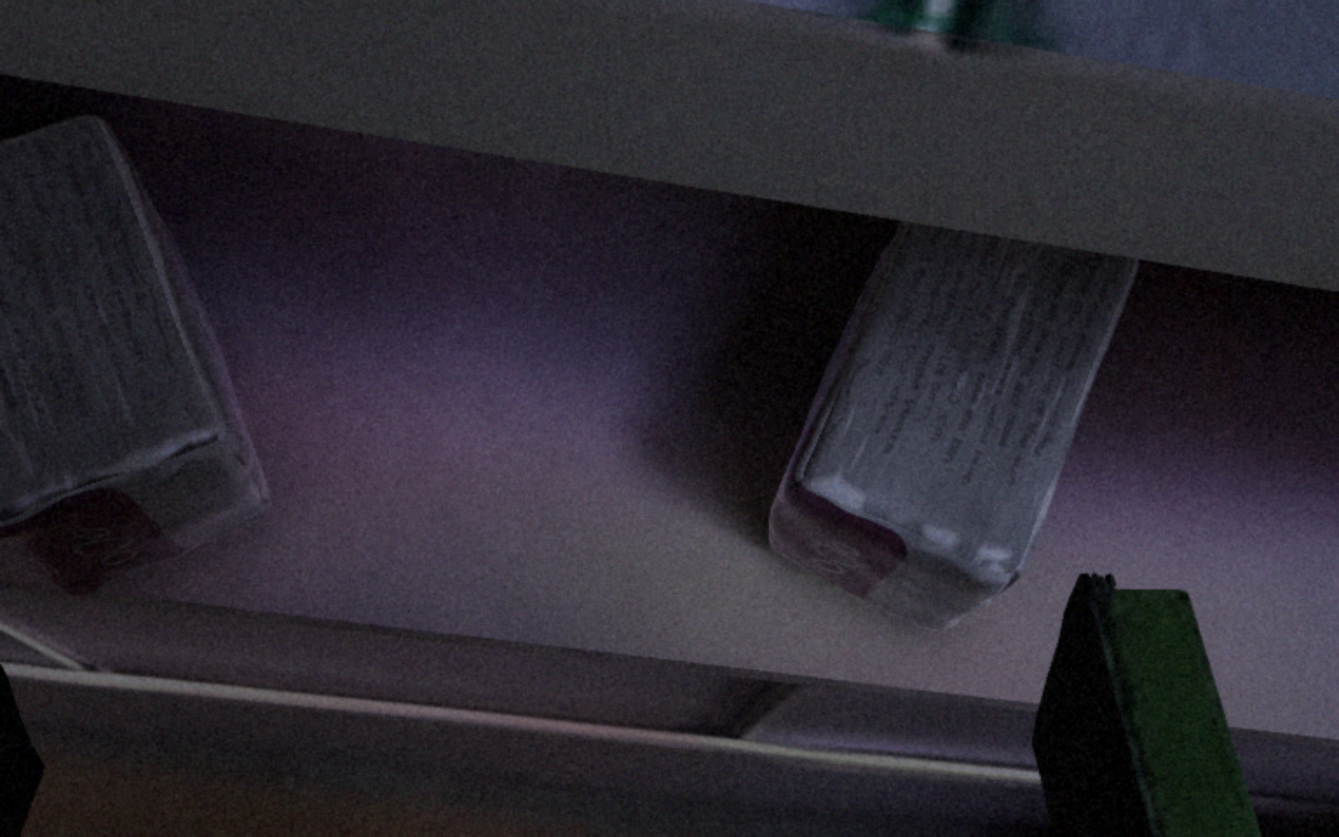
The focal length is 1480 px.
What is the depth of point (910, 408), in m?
0.36
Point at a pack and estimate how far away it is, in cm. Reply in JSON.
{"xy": [975, 468], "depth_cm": 36.0}
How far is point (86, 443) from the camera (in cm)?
34.7
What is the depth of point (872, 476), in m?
0.36
